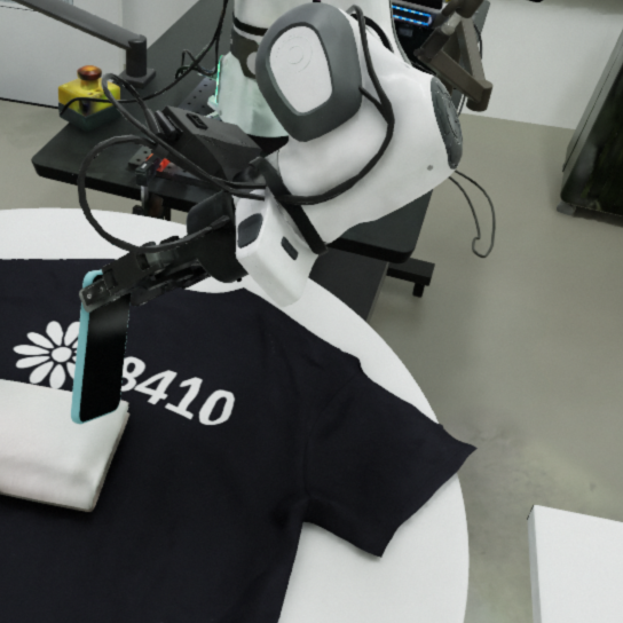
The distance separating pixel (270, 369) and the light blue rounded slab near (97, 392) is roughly 10 in.
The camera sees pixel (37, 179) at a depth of 101 in.
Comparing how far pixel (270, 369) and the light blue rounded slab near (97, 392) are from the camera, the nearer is the light blue rounded slab near (97, 392).
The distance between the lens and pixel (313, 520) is 33 in.
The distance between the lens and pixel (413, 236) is 48 in.
